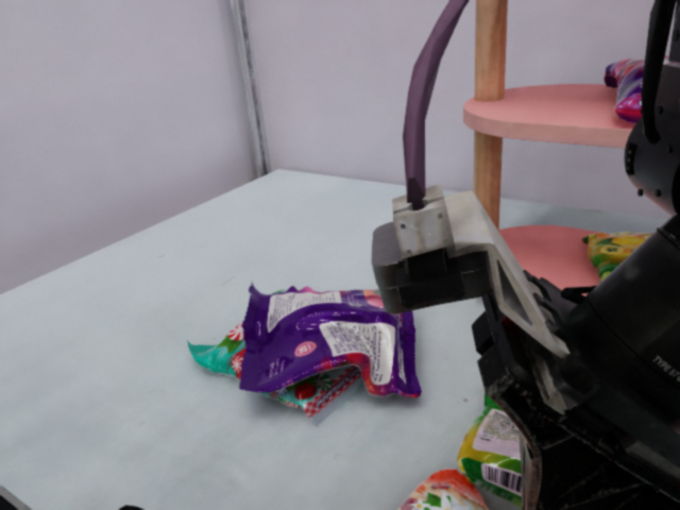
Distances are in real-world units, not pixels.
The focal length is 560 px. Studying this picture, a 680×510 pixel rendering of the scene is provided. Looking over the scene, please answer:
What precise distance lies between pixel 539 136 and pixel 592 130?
0.138 feet

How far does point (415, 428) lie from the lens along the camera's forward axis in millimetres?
433

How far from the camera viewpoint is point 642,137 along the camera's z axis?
26.6cm

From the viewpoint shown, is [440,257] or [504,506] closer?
[440,257]

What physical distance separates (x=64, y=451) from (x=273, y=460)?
17.0 cm

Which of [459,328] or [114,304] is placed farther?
[114,304]

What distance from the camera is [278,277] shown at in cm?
68.1

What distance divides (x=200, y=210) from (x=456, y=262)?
2.543ft

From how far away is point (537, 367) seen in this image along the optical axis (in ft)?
0.664

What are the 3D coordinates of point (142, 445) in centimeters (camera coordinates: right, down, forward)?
(-15.5, 15.0, 44.1)

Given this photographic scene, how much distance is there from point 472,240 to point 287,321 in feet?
1.013

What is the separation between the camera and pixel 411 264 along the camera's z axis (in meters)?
0.190

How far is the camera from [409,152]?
7.13 inches

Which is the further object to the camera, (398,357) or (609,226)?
(609,226)

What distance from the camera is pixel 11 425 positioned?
47.6 cm

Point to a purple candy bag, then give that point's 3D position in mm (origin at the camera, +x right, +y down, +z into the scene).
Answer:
(282,333), at (-50, 67, 483)

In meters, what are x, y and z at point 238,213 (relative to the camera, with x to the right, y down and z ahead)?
(-0.162, -0.067, 0.896)

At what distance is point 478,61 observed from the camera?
1.805ft
